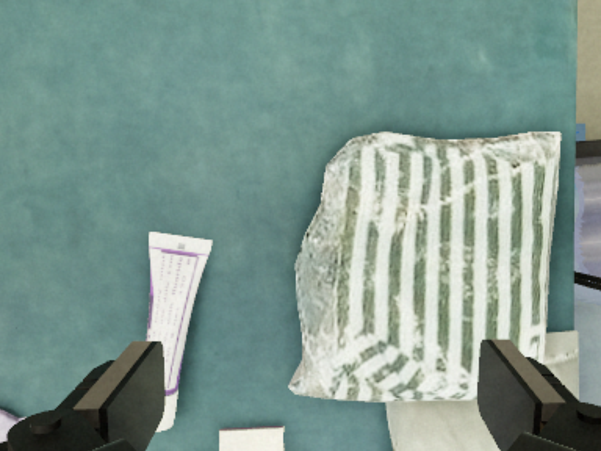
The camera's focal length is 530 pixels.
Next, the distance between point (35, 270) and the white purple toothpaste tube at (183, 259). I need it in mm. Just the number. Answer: 124
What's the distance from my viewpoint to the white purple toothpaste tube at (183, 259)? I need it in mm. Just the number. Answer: 457
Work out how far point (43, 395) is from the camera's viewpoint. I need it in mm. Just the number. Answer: 490
